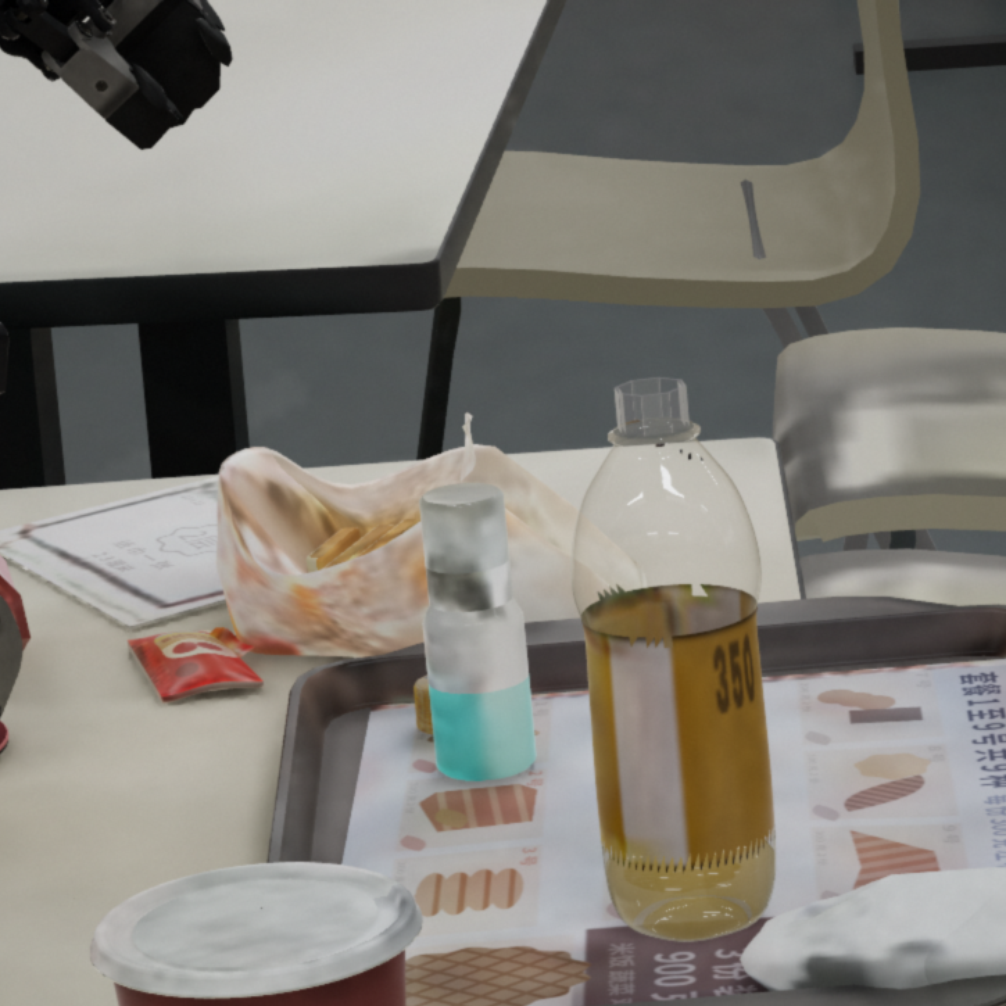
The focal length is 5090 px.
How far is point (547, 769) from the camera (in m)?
1.858
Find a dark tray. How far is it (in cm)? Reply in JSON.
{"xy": [790, 638], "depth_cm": 195.5}
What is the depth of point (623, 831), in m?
1.664
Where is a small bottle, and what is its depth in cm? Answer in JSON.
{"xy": [484, 704], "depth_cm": 184.2}
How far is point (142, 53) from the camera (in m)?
2.110
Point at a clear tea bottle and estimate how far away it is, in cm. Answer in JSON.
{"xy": [640, 607], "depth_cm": 163.3}
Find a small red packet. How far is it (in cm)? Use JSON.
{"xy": [183, 659], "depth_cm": 201.1}
